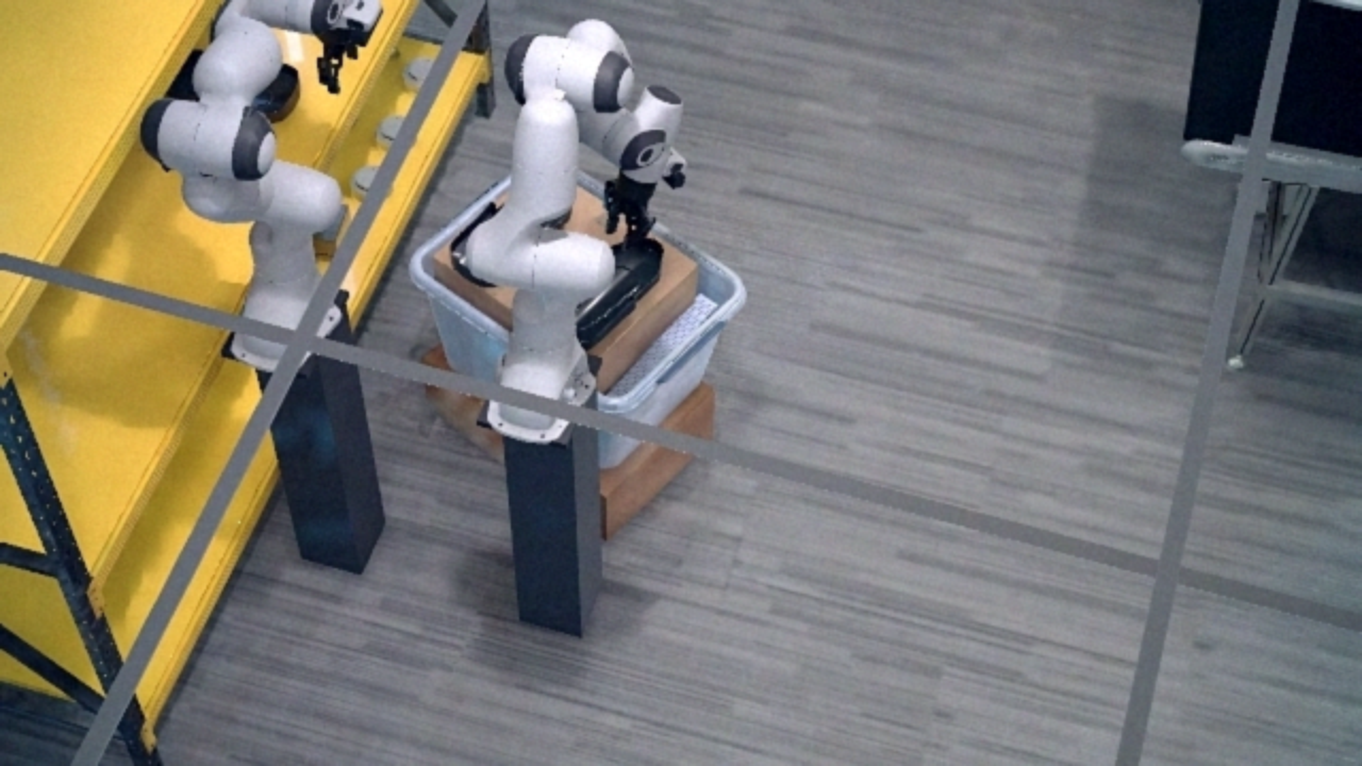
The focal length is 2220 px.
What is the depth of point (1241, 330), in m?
5.04
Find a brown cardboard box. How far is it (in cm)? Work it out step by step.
Pixel: (654, 322)
Edges: (607, 389), (680, 251)
Span in the image = sqrt((680 - 607)^2 + (389 - 251)^2) = 156 px
Actual span: about 32.2 cm
Distance = focal length * actual span / span in the image = 2220 * 32.2 / 156 = 458.2 cm
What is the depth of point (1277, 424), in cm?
504.7
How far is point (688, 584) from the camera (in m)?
4.78
